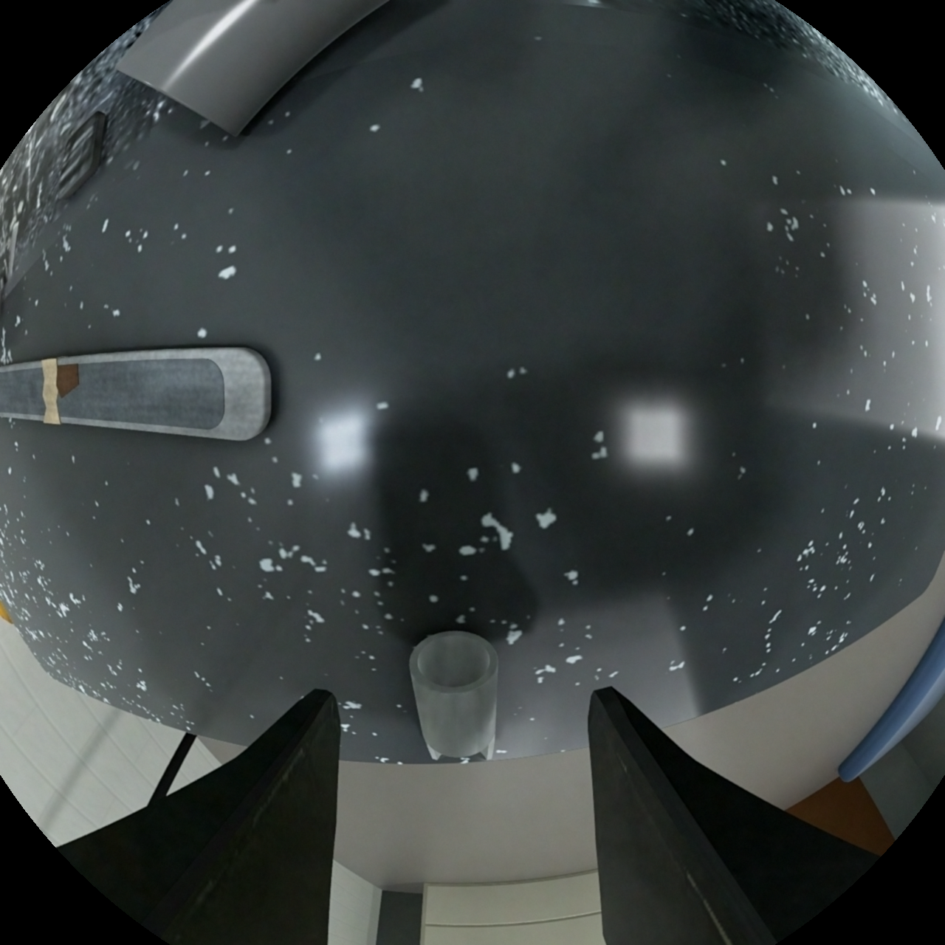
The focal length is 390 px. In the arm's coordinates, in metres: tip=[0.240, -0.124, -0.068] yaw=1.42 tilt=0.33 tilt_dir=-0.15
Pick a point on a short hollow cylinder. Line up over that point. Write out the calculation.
Short hollow cylinder: at (460, 672)
Where the gripper would land: (467, 714)
Error right in the image ≈ -0.002 m
Error up in the image ≈ -0.005 m, ignoring height (the point only appears above the landing spot because of the viewpoint)
Image right, in the arm's axes = (cos(yaw), sin(yaw)) = (cos(1.42), sin(1.42)) = (0.150, 0.989)
Image up, in the arm's axes = (-sin(yaw), cos(yaw)) = (-0.989, 0.150)
Move = error right × image right + error up × image up = -0.002 × (0.150, 0.989) + (-0.005) × (-0.989, 0.150) = (0.005, -0.003) m
Target = tip + move = (0.240, -0.124) + (0.005, -0.003) = (0.245, -0.127) m
Distance to move = √(0.005² + (-0.003)²) = 0.006 m
Lined up already (within 0.02 m)? 0.006 < 0.02, so yes
